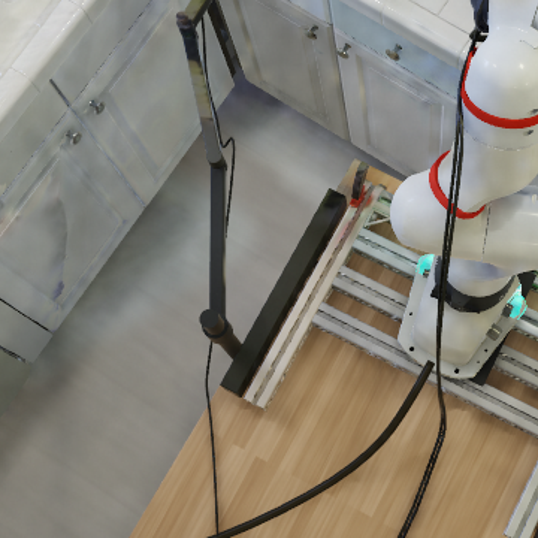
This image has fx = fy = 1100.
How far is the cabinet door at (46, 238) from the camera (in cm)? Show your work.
Real size ≈ 37.3 cm
Opposite edges: (1, 298), (107, 157)
Apparent size = sqrt((107 - 1)^2 + (298 - 157)^2) = 176 px
Depth = focal length * real size / apparent size = 1100 * 37.3 / 176 = 233.1 cm
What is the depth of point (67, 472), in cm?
265.7
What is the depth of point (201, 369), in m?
2.711
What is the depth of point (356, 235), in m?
1.818
